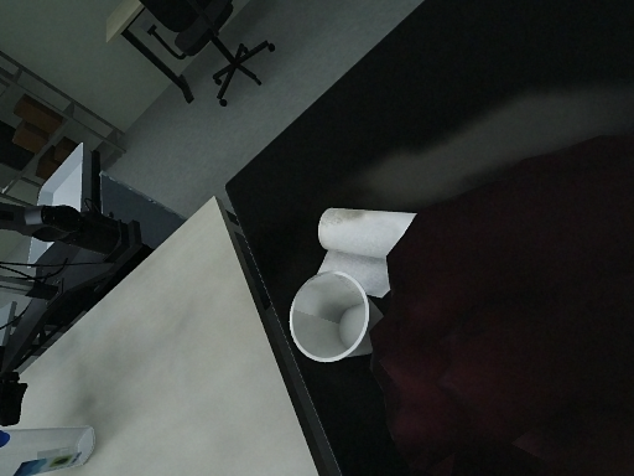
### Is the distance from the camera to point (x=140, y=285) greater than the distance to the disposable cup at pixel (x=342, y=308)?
yes

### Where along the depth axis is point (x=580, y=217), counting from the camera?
approximately 148 mm

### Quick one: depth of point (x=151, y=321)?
approximately 682 mm

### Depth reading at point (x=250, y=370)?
approximately 502 mm

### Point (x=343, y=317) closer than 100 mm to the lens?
no

